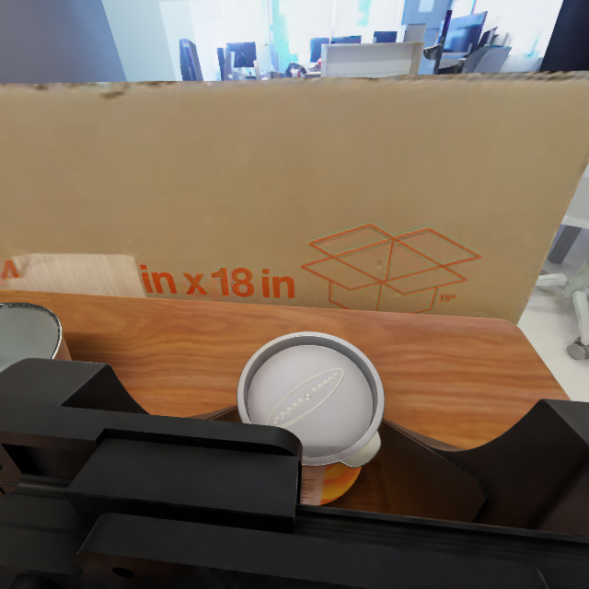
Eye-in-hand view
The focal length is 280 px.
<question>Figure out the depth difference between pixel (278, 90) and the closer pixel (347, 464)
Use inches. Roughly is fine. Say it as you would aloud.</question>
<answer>four inches</answer>
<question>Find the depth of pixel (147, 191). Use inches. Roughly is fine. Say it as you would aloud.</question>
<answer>ten inches</answer>
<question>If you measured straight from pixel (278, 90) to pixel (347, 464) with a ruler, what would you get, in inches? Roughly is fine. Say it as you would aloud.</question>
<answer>nine inches</answer>
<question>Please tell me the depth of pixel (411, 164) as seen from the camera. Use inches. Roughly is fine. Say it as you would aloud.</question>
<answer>nine inches</answer>
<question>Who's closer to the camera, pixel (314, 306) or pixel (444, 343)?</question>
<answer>pixel (444, 343)</answer>
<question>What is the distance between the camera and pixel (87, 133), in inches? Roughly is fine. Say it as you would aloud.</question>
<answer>nine inches</answer>
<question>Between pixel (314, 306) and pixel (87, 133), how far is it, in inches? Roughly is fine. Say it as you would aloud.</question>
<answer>ten inches</answer>
